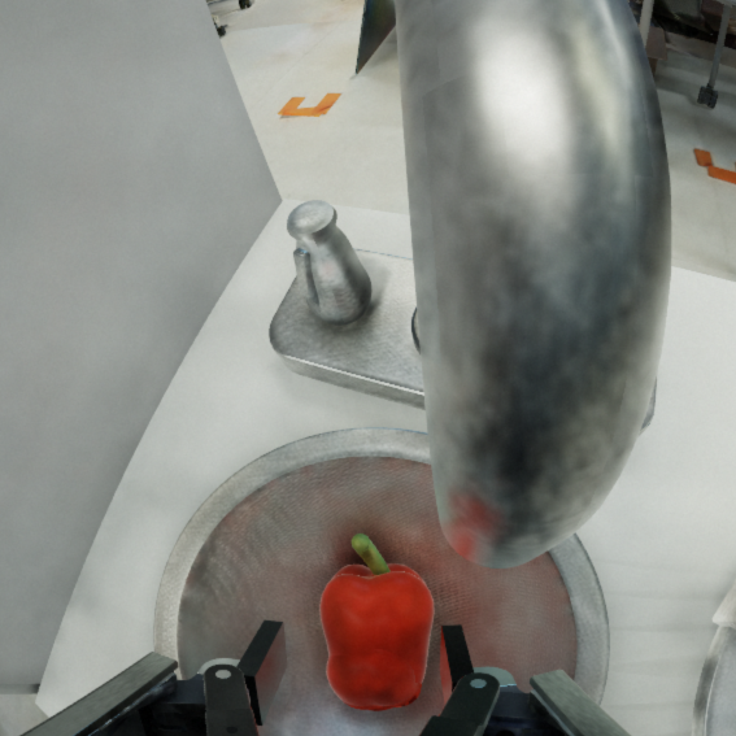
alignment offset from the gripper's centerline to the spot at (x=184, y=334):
8.7 cm to the left / 11.9 cm up
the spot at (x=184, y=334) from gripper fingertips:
15.4 cm
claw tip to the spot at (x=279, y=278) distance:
16.7 cm
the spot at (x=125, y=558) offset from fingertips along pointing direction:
0.7 cm
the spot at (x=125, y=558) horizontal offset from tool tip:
10.0 cm to the left
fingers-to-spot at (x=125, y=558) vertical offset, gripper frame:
2.1 cm up
